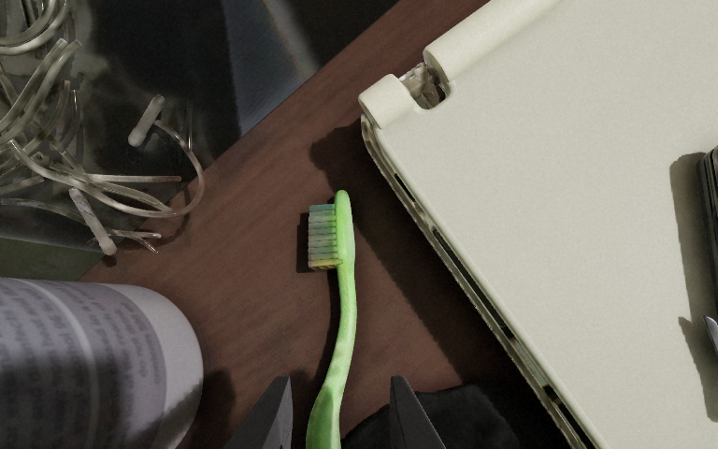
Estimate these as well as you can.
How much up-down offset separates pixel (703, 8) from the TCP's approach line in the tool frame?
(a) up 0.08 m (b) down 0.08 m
(a)
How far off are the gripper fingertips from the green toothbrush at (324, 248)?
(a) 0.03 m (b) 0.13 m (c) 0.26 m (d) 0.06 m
(d)
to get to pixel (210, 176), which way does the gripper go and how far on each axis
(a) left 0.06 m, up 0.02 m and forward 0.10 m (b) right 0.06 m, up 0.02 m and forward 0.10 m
(a)
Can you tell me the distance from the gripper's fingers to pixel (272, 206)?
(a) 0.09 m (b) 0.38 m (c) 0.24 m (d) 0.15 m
(a)
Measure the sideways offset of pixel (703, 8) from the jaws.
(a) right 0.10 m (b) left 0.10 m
(a)
